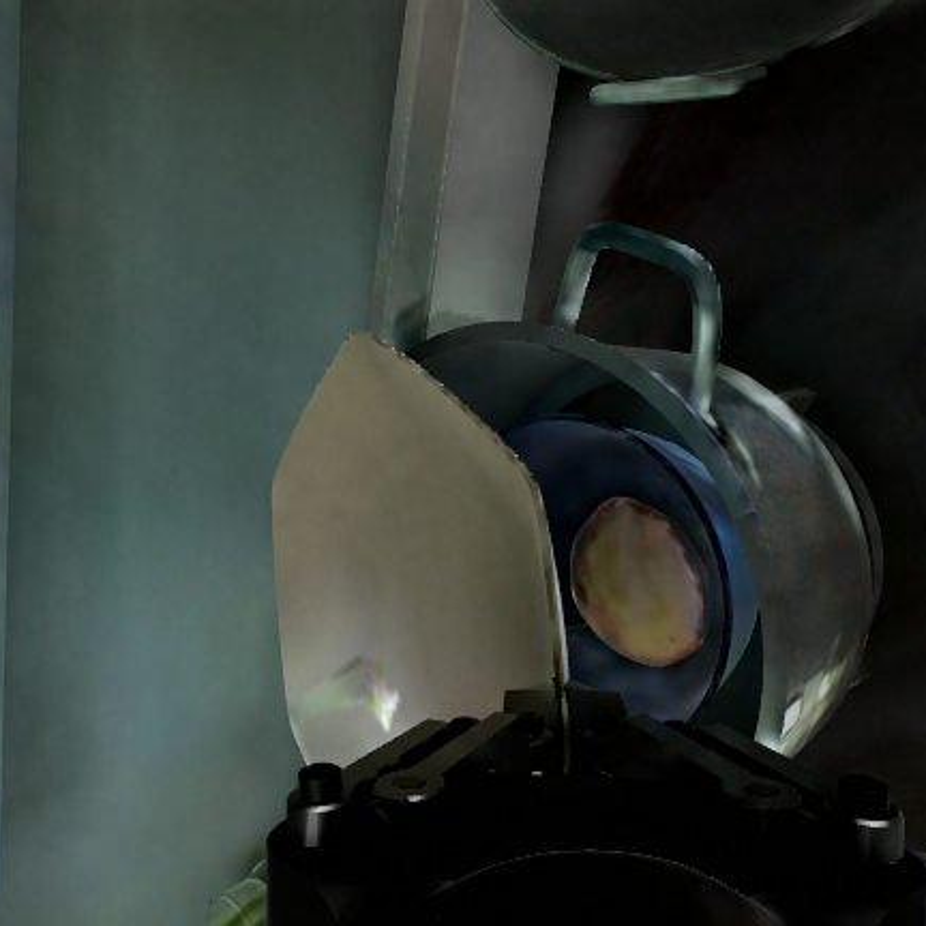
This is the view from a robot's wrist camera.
Operator: The round flat dough — how wide is it in reality? Answer in mm. Tell me briefly.
Robot: The real-world width of the round flat dough is close to 89 mm.
Operator: What's the depth to the round flat dough? Answer in mm. Tell me briefly.
Robot: The round flat dough has a depth from the camera of 421 mm.
